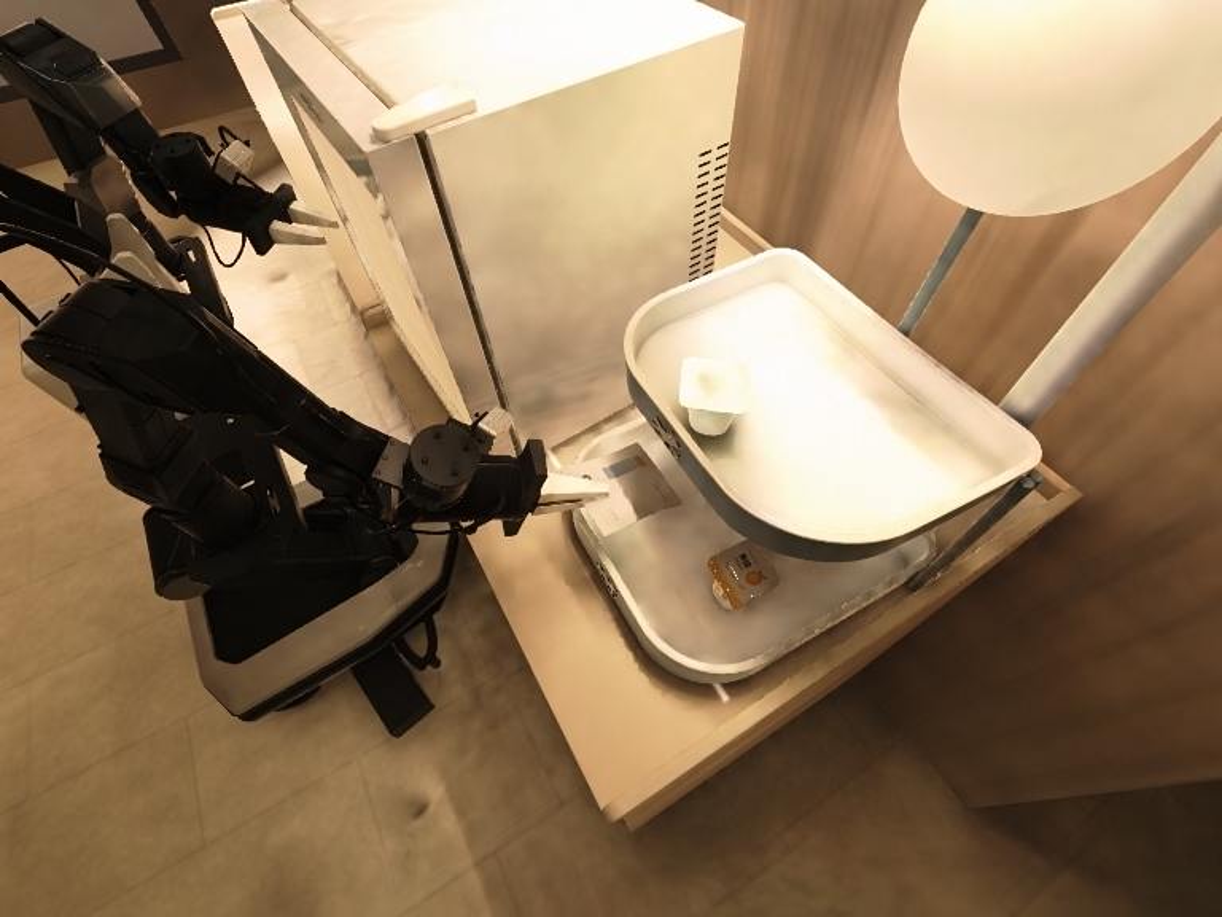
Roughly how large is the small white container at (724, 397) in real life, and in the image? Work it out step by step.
Physical span ≈ 7.1 cm
Edges: (714, 359), (714, 434)
Apparent span = 434 - 359 = 75 px
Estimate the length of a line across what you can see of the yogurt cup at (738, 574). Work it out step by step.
Physical span ≈ 7.9 cm
Edges: (713, 589), (769, 557)
Apparent span = √((769 - 713)² + (589 - 557)²) = 64 px
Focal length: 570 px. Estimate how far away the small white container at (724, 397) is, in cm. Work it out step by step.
Depth = focal length × physical span / apparent span = 570 × 7.1 / 75 = 54.0 cm
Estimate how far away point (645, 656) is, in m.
0.66
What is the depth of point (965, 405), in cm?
53.1
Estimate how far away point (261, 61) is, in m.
1.62
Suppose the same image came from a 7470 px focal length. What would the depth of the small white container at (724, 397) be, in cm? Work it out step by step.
Depth = focal length × physical span / apparent span = 7470 × 7.1 / 75 = 707.2 cm
